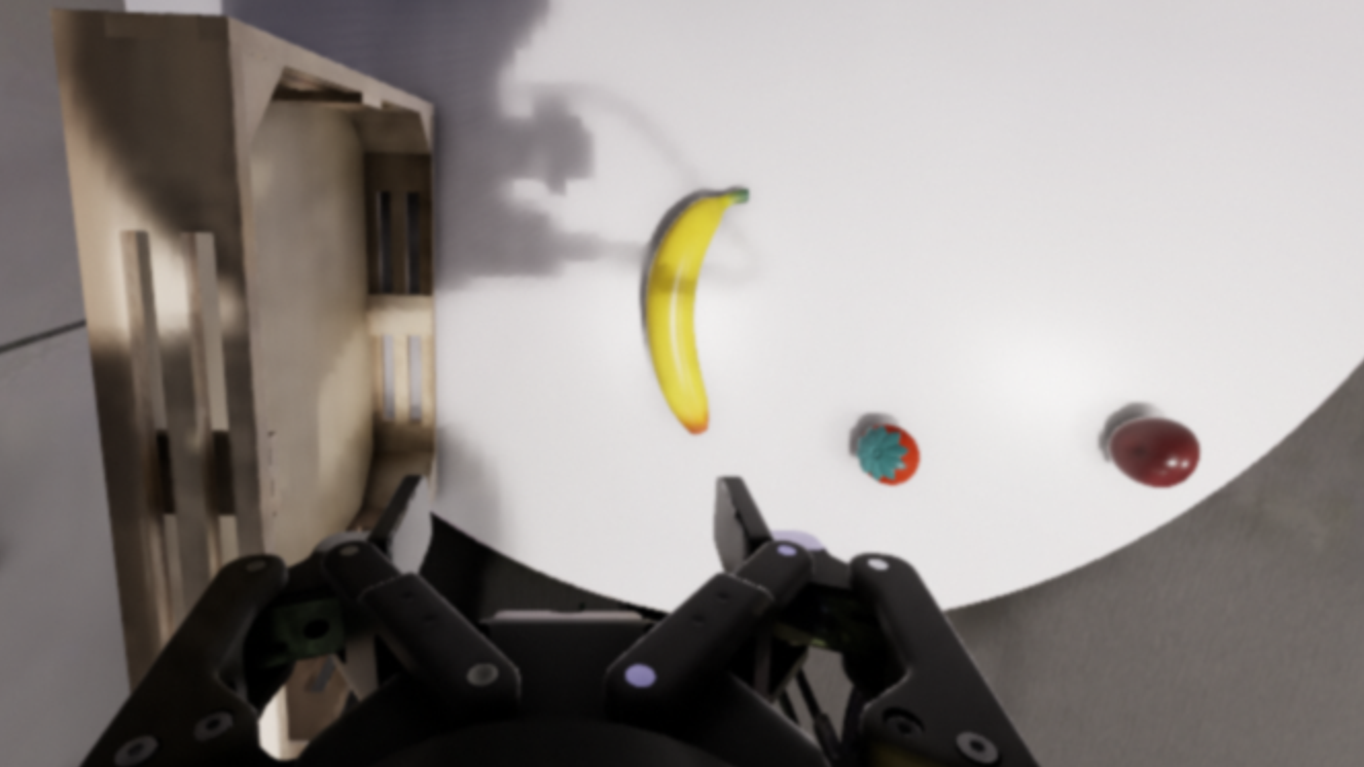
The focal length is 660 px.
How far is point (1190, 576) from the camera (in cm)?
140.5
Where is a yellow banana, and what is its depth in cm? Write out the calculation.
Pixel: (684, 258)
Opposite edges: (668, 406), (705, 197)
Size in pixels = sqrt((705 - 668)^2 + (406 - 197)^2) = 212 px
Real size: about 15.3 cm
Depth = focal length * real size / size in pixels = 660 * 15.3 / 212 = 47.6 cm
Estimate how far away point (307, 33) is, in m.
0.462
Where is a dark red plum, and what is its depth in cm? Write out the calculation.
Pixel: (1142, 451)
Opposite edges: (1154, 417), (1154, 487)
Size in pixels = 487 - 417 = 70 px
Real size: about 5.1 cm
Depth = focal length * real size / size in pixels = 660 * 5.1 / 70 = 48.1 cm
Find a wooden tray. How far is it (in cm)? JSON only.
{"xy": [276, 367], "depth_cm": 34.5}
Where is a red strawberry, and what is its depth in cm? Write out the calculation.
Pixel: (879, 459)
Opposite edges: (887, 423), (887, 484)
Size in pixels = 484 - 423 = 61 px
Real size: about 4.5 cm
Depth = focal length * real size / size in pixels = 660 * 4.5 / 61 = 48.7 cm
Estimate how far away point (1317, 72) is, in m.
0.475
